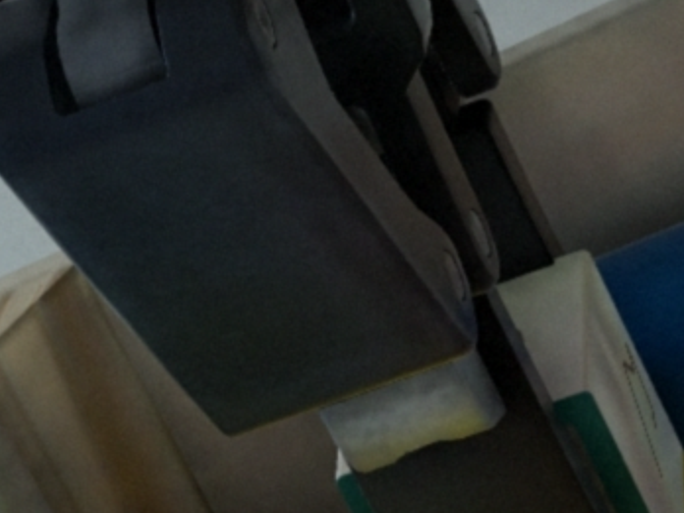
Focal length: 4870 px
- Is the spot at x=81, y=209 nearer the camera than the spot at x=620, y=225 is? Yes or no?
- yes
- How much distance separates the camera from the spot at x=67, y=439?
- 0.584 meters
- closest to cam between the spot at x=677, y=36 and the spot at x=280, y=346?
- the spot at x=280, y=346
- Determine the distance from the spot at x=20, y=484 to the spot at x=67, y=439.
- 0.015 meters
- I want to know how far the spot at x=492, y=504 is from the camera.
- 0.516 meters
